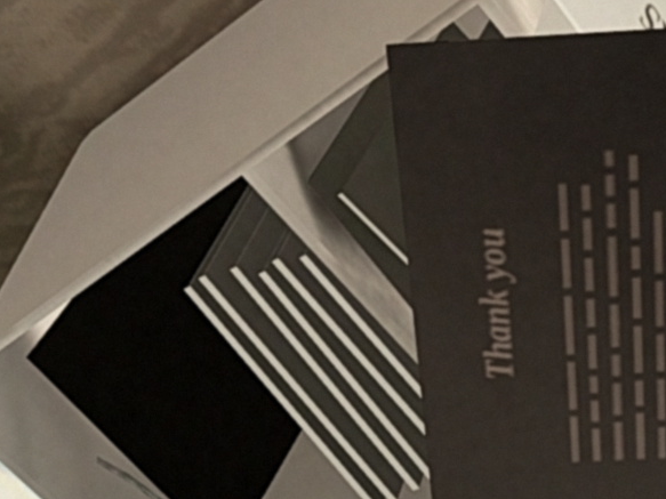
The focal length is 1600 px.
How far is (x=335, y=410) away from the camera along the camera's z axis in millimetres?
286

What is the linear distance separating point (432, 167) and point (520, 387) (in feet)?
0.14

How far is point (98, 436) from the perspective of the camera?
0.30 m

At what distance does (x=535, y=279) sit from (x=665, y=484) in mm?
45

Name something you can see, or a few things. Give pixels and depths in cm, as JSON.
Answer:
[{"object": "black thank-you card", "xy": [559, 352], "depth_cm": 25.4}]

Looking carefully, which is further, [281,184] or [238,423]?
[238,423]

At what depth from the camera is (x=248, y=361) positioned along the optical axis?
10.98 inches

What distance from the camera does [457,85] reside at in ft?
0.77

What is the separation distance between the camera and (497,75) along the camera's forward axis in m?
0.23

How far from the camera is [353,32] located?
25.6cm

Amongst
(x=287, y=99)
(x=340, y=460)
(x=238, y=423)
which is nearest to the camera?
(x=287, y=99)

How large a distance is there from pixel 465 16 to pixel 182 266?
0.08 metres

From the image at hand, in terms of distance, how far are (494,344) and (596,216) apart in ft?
0.09

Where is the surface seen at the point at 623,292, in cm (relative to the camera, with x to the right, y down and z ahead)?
(4.5, 0.7, 24.8)

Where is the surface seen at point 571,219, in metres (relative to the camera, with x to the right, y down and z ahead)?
(0.036, -0.005, 0.243)

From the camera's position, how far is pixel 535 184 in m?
0.24

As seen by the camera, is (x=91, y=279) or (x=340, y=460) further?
(x=340, y=460)

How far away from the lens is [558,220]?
0.797 ft
